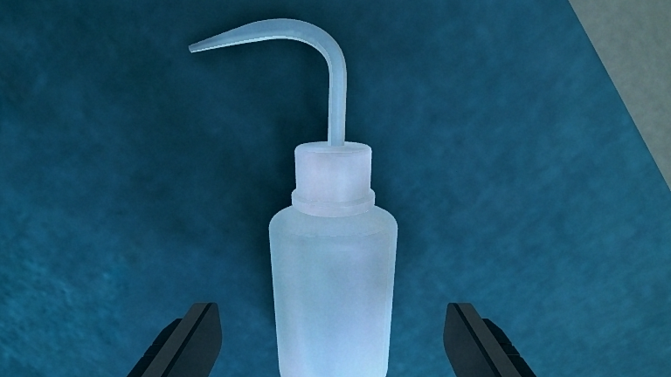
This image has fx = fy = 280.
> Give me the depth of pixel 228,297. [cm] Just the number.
15.4
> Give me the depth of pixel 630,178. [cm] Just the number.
13.5
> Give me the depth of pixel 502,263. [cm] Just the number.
14.9
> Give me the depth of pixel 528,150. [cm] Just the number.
13.1
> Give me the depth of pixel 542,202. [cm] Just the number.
13.9
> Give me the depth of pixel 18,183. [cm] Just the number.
13.5
